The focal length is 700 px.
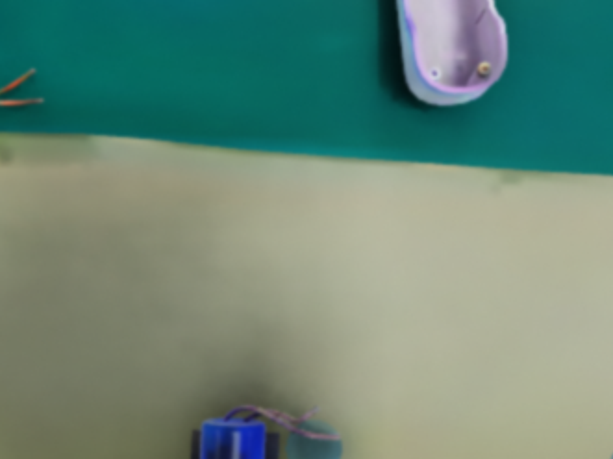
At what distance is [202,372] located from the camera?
0.215 meters

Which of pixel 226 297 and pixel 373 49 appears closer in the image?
pixel 226 297

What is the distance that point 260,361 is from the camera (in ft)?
0.706

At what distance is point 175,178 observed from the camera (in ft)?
0.728

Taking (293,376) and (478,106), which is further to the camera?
(478,106)

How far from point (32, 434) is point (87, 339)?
33 mm

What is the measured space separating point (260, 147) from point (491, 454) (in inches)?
4.79

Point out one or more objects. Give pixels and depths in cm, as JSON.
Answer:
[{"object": "pink shell", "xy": [469, 45], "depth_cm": 23.5}]

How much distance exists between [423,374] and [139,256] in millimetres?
95

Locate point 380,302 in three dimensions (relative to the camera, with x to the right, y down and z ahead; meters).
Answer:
(0.023, 0.023, 0.218)

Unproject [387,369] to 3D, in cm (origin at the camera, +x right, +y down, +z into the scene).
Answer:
(2.5, 4.3, 21.6)

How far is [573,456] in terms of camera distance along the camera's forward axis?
214mm

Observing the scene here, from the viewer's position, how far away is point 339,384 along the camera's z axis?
0.705 ft

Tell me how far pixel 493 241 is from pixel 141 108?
12.3 centimetres

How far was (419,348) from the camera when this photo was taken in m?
0.217

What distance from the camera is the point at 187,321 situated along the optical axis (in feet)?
0.710

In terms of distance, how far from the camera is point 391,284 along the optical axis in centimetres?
21.9
